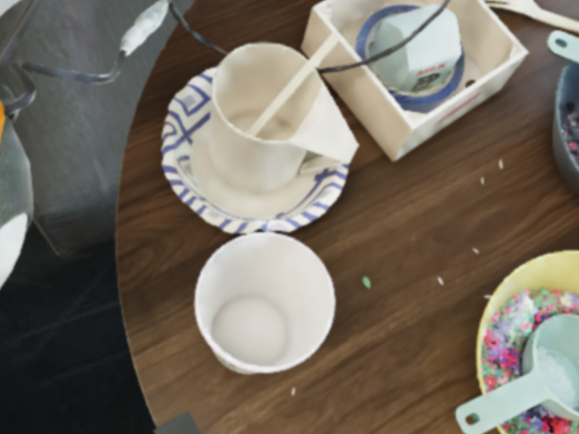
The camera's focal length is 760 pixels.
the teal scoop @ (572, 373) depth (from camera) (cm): 59
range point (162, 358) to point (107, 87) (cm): 95
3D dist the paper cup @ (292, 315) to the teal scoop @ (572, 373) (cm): 23
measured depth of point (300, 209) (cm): 61
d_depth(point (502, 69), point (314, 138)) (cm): 8
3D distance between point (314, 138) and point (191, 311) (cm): 17
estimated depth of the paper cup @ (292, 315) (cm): 57
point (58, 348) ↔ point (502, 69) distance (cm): 120
